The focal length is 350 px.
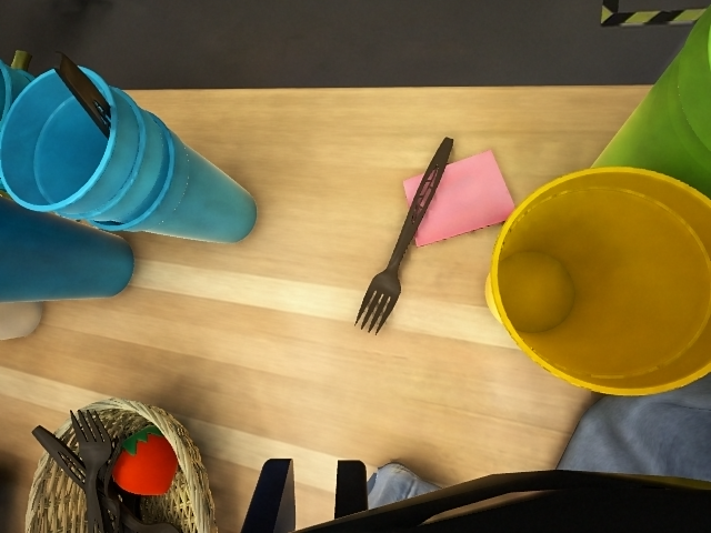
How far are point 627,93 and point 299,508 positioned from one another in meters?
0.400

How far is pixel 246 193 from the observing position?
297mm

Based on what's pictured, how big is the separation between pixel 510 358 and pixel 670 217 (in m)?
0.140

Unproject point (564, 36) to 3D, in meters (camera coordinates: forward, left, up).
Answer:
(1.218, -0.736, 0.810)

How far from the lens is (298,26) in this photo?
1.465 meters

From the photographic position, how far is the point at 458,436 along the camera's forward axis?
9.95 inches

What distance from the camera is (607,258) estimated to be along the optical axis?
0.195 m

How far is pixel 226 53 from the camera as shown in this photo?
153.0 centimetres

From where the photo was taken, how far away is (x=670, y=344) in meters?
0.141

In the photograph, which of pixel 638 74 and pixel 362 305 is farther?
pixel 638 74

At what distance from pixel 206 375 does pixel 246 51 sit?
63.80 inches

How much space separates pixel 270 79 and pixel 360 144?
1401 millimetres

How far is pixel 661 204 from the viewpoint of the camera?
141 millimetres

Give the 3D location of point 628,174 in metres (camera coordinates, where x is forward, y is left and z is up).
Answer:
(0.134, -0.106, 0.036)

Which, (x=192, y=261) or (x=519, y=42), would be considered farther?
(x=519, y=42)

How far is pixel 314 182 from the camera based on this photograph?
11.96 inches

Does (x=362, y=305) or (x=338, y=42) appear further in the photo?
(x=338, y=42)
